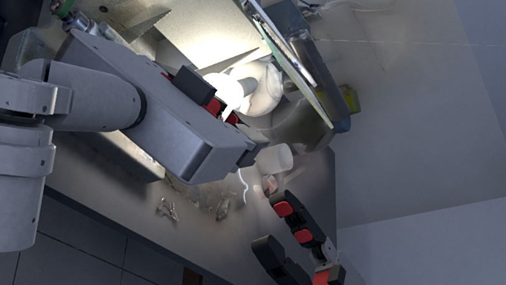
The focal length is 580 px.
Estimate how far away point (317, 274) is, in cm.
116.8
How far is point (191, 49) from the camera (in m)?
0.966
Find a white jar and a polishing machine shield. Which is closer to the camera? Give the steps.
White jar: pixel (277, 162), depth ≈ 143.4 cm
Polishing machine shield: pixel (273, 43), depth ≈ 79.8 cm
Comparison: 79.8 < 143.4
Closer: polishing machine shield
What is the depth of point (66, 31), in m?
0.781
